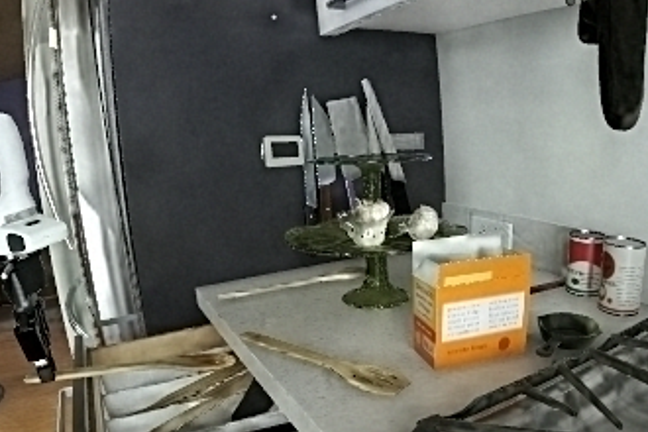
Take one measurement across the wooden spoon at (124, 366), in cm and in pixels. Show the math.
Real size ≈ 25.8 cm
Opposite edges: (55, 371), (235, 359)
Size in pixels = √((235 - 55)² + (371 - 359)²) = 180 px
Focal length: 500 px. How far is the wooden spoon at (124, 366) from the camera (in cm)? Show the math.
Depth = focal length · real size / size in pixels = 500 · 25.8 / 180 = 71.7 cm
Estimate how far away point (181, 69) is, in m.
0.892
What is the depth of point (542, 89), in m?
0.829
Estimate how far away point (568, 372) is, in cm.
44.8
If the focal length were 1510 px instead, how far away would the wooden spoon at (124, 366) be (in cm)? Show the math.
Depth = focal length · real size / size in pixels = 1510 · 25.8 / 180 = 216.4 cm
